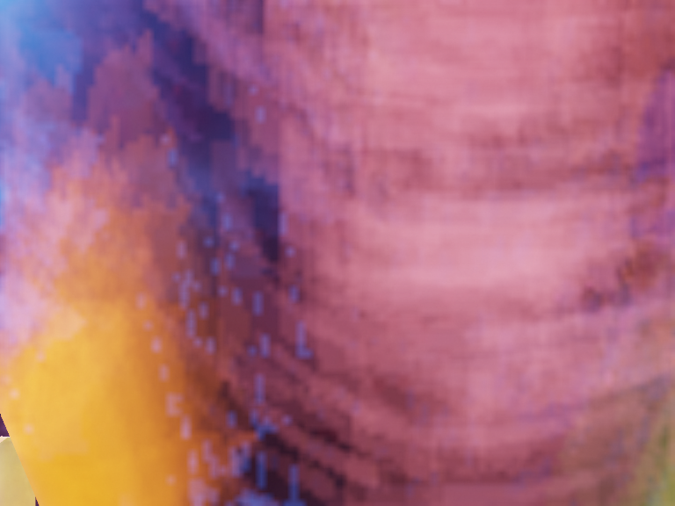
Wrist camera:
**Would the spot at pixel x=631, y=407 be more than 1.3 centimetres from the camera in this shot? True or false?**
true

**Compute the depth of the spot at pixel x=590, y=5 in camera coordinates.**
approx. 2.2 centimetres

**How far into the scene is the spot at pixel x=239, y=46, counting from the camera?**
approx. 2.4 centimetres

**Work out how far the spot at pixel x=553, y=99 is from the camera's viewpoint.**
approx. 2.4 centimetres

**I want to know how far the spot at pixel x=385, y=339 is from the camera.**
approx. 2.9 centimetres

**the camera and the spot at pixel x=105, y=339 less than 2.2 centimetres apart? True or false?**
false

